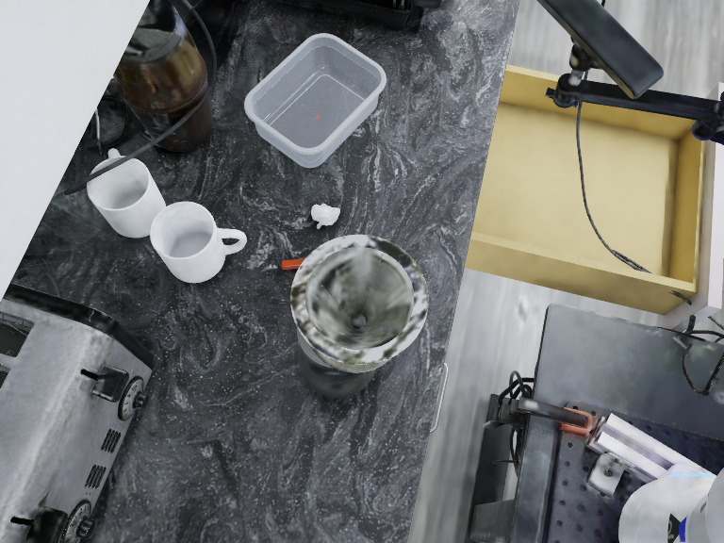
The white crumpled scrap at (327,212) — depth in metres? Its depth is about 0.88 meters.
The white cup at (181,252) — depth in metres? Its depth is about 0.85 meters.
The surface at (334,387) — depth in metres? Its depth is about 0.75 meters.
